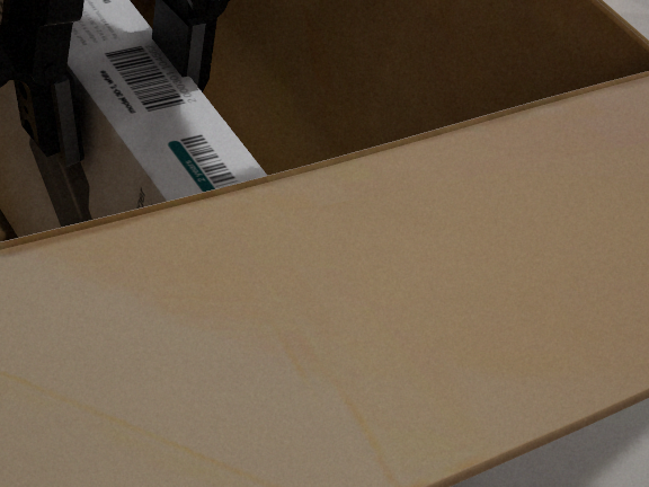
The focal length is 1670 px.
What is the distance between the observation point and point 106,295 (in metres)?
0.36

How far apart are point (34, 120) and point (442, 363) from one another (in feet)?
0.77

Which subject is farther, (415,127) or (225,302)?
(415,127)

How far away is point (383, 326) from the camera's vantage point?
0.36 meters

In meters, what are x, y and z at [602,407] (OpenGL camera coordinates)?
(0.056, -0.033, -0.340)

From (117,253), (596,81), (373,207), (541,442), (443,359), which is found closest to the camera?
(541,442)

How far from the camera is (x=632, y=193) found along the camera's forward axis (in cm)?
43.9

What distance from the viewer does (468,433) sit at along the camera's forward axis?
1.066ft

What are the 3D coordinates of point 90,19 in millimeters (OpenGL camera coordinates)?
(-80, 77, -571)

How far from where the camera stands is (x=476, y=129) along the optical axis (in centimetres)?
46.7

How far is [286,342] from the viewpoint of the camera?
348mm

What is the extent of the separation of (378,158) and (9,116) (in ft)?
0.69

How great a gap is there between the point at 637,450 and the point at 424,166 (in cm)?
29.0

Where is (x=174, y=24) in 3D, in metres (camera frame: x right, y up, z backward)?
(-0.050, 0.073, -0.555)

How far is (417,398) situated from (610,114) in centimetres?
18.2

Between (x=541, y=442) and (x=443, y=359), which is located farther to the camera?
(x=443, y=359)

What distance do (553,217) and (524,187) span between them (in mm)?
17

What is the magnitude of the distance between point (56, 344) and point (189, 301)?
0.114 ft

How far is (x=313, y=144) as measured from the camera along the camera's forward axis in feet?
2.18

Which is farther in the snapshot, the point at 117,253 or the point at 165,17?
the point at 165,17

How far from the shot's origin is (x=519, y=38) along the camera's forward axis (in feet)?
1.89

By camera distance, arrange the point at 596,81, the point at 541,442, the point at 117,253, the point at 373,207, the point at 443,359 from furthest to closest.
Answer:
the point at 596,81 → the point at 373,207 → the point at 117,253 → the point at 443,359 → the point at 541,442

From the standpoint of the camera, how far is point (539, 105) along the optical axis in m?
0.49
